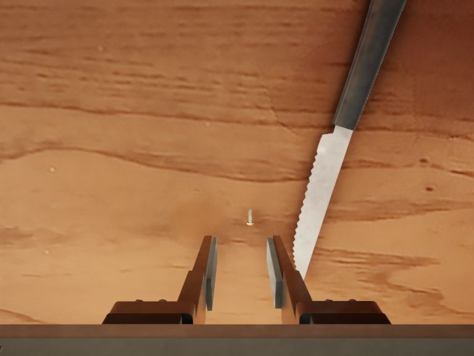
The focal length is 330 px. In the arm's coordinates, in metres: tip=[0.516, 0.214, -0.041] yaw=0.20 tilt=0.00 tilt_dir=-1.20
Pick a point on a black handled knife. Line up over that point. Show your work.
Black handled knife: at (374, 24)
Where the gripper would land: (241, 233)
Offset right in the picture ≈ 0.066 m
Offset up in the picture ≈ 0.117 m
Picture right, in the arm's axes = (cos(yaw), sin(yaw)) = (cos(0.20), sin(0.20)) = (0.980, 0.199)
Picture up, in the arm's axes = (-sin(yaw), cos(yaw)) = (-0.199, 0.980)
Move = offset right * picture right + offset up * picture up = 0.066 * (0.980, 0.199) + 0.117 * (-0.199, 0.980) = (0.041, 0.128) m
Goal = tip + move = (0.516, 0.214) + (0.041, 0.128) = (0.557, 0.342) m
Distance to move = sqrt(0.041^2 + 0.128^2) = 0.134 m
Lined up to begin with (within 0.02 m)? 0.134 >= 0.02, so no
